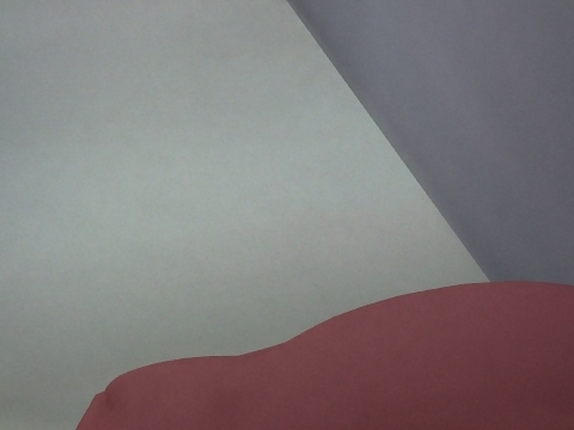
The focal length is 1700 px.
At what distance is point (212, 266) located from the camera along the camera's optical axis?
20.49 inches

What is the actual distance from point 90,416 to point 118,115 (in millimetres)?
255

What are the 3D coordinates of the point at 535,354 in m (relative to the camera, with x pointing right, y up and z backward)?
(0.049, -0.027, -0.332)

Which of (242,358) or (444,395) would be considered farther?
(242,358)

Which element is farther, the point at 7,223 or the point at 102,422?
the point at 7,223

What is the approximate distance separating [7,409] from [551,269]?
0.509 feet

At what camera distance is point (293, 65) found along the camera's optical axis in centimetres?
62.2

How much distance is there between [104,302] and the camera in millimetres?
505

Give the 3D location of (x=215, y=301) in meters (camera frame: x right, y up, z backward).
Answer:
(-0.021, -0.026, -0.506)

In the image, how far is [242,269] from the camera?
520mm

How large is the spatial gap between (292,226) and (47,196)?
0.081 meters

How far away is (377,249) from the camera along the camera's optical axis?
1.737 feet

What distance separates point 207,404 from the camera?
0.332 m

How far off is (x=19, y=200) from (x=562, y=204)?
0.602 ft

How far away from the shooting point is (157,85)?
1.996ft

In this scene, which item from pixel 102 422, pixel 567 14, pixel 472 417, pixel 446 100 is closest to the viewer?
pixel 472 417

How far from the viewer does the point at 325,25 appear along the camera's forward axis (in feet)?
2.044

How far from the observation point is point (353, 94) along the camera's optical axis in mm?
606

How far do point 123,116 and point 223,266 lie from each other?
9.4 cm

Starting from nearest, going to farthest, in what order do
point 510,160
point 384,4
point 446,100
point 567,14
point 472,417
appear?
1. point 472,417
2. point 567,14
3. point 510,160
4. point 446,100
5. point 384,4

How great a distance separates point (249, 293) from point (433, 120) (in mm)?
84

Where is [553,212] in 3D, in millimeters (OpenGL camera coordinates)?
(73, 1, -466)
